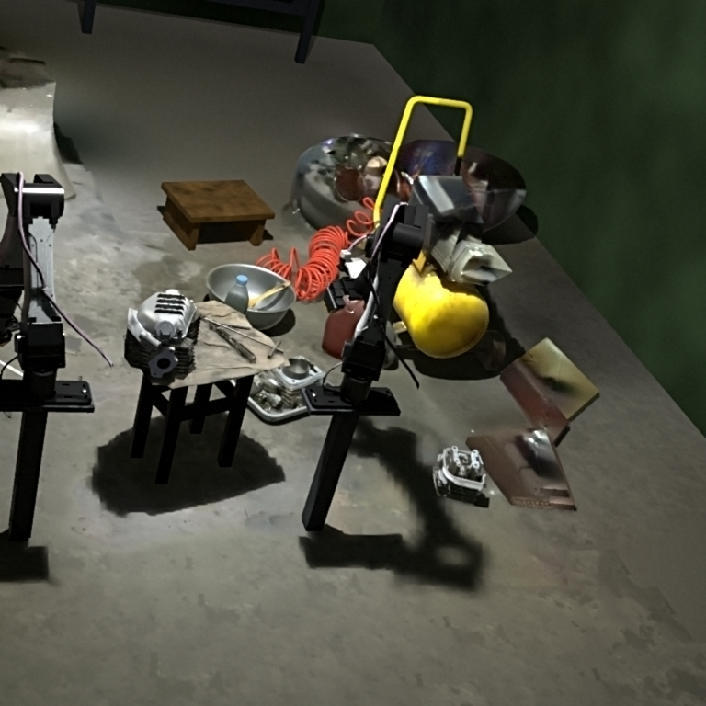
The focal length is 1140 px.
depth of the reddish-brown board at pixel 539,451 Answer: 307 cm
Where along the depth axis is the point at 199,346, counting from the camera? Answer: 256 cm
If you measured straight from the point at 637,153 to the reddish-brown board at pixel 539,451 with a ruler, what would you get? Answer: 126 cm
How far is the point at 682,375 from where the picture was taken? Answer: 354 cm
